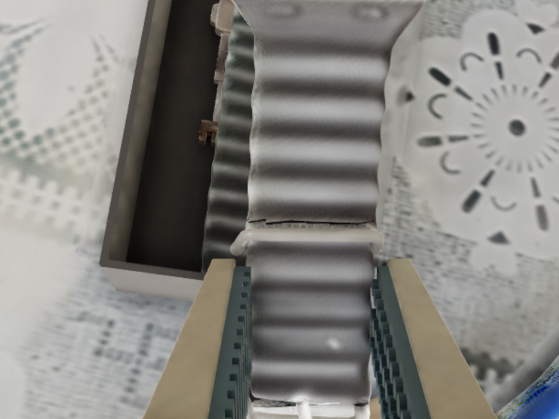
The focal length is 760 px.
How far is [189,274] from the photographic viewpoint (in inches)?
6.92

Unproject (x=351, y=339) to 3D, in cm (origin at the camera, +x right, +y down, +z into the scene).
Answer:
(1.4, 2.5, 14.4)

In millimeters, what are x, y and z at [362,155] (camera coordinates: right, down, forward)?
(15, -10, 134)

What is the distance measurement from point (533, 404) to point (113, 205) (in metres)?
0.117

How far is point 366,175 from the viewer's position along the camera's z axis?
13.6 cm

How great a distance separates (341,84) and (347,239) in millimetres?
27

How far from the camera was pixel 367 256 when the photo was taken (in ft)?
0.457

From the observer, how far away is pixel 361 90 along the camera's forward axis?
0.437 ft

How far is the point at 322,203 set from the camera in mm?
136

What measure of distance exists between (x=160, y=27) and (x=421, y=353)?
137 millimetres

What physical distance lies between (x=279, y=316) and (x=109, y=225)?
5.5 centimetres

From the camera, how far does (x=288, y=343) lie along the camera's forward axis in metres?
0.145

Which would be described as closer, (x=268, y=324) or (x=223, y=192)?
(x=268, y=324)

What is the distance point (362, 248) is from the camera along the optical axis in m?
0.138

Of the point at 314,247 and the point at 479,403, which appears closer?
the point at 479,403

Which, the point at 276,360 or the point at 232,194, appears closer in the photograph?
the point at 276,360

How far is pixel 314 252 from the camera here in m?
0.139
